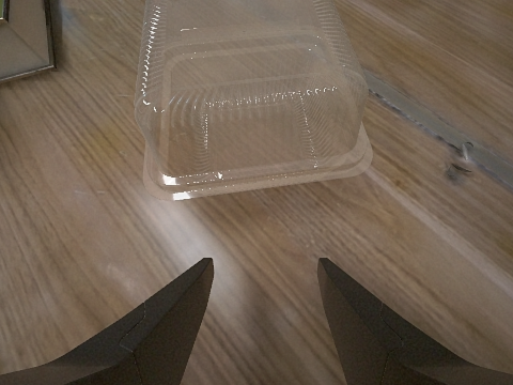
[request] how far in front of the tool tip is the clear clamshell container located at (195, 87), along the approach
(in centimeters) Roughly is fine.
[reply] Roughly 1 cm.
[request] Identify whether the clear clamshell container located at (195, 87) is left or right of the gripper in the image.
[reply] Left, judging by the image.
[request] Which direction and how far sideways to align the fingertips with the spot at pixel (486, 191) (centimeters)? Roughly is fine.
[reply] About 17 cm right, I think.
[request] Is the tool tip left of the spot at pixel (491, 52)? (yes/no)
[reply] yes
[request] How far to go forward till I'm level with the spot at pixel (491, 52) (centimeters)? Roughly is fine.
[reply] Approximately 17 cm.
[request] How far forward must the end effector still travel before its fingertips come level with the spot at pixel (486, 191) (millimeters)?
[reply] Roughly 69 mm.
